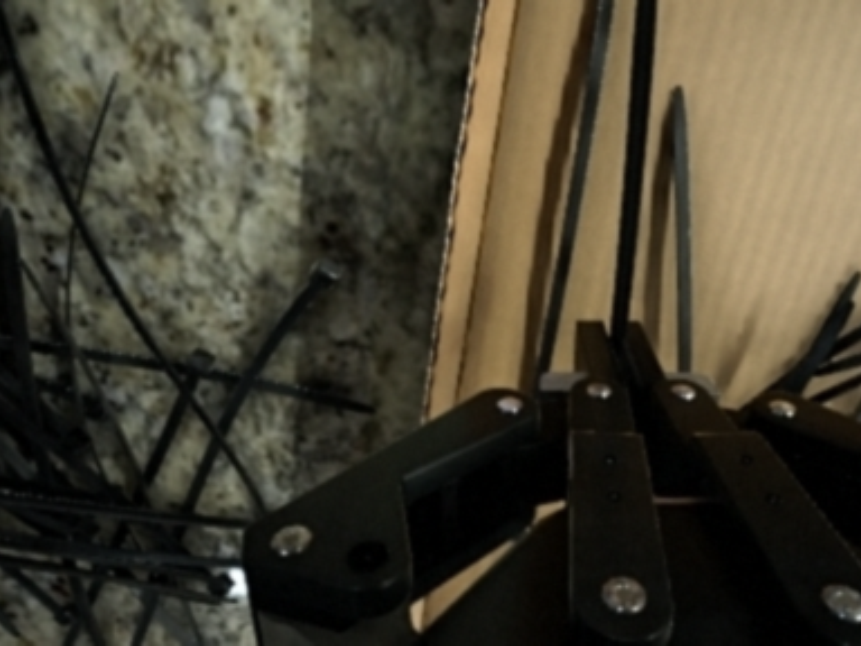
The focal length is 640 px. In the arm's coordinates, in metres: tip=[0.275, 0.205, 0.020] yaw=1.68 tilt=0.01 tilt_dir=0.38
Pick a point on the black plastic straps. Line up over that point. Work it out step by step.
Black plastic straps: pixel (7, 395)
Going straight down, the gripper lands at: (590, 302)
Offset right in the image ≈ -0.192 m
Offset up in the image ≈ -0.031 m
Image right, in the arm's axes = (cos(yaw), sin(yaw)) = (cos(1.68), sin(1.68)) = (-0.109, 0.994)
Image up, in the arm's axes = (-sin(yaw), cos(yaw)) = (-0.994, -0.109)
Move = offset right × image right + offset up × image up = -0.192 × (-0.109, 0.994) + (-0.031) × (-0.994, -0.109) = (0.052, -0.187) m
Goal = tip + move = (0.275, 0.205) + (0.052, -0.187) = (0.327, 0.018) m
Length of the move = √(0.052² + (-0.187)²) = 0.194 m
Lined up before moving (within 0.02 m)? 0.194 ≥ 0.02, so no
